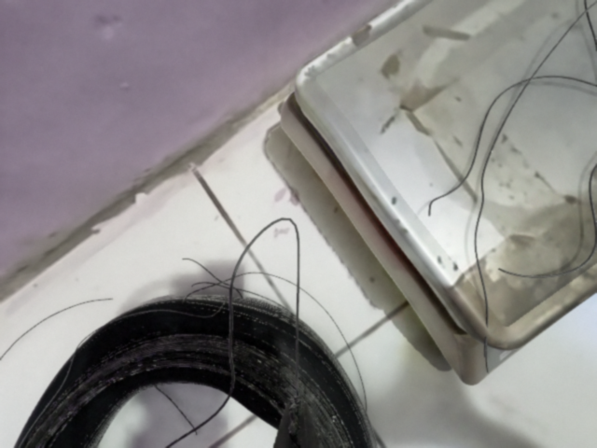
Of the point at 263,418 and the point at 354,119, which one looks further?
the point at 263,418

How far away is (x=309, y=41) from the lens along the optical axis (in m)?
0.26

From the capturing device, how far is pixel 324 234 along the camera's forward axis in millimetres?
297

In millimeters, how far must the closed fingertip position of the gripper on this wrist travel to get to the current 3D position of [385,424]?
250

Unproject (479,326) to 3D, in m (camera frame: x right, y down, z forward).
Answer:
(0.110, 0.062, 0.158)

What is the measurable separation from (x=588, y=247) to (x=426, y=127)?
0.404 feet

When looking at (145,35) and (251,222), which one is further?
(251,222)

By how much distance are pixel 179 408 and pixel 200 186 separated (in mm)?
245

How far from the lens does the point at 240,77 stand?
24.0cm

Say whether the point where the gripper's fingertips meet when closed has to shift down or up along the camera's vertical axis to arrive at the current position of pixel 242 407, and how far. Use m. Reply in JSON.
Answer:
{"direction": "down", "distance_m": 0.129}

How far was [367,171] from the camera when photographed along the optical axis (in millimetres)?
169

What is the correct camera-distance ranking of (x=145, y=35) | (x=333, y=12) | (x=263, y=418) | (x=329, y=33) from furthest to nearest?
(x=329, y=33) > (x=333, y=12) > (x=263, y=418) > (x=145, y=35)

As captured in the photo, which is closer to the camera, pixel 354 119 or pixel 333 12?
pixel 354 119

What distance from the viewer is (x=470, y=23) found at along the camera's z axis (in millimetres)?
182

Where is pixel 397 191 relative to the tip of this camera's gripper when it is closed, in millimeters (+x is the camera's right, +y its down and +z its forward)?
(65, -90, 73)

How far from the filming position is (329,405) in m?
0.23

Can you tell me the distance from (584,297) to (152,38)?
309mm

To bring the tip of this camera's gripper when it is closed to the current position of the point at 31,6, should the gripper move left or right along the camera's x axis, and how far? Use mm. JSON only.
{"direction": "left", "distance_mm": 121}

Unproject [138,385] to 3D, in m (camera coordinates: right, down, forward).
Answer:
(-0.148, 0.150, 0.241)

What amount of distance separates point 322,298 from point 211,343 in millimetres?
124

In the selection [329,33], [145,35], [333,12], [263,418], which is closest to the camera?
[145,35]

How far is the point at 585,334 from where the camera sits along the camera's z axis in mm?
284

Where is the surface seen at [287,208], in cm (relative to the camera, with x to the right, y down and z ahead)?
(-1.2, -1.8, 30.0)

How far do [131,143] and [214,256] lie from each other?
0.14m

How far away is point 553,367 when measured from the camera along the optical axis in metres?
0.28

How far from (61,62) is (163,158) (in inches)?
5.07

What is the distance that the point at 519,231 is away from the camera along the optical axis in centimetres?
16.4
